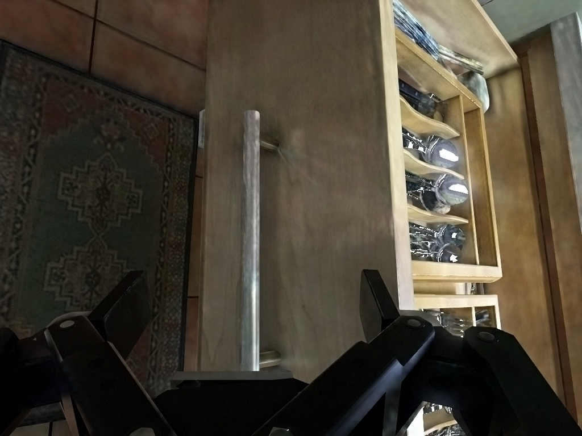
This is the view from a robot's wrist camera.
Q: camera to the spoon @ (455, 191) distance pls
Tell me briefly.
A: Around 55.8 cm.
Q: camera to the spot at (262, 153) distance pls
Tell me briefly.
A: Around 31.1 cm.
Q: camera to the spot at (188, 66) distance pls
Tell me briefly.
A: Around 118.6 cm.
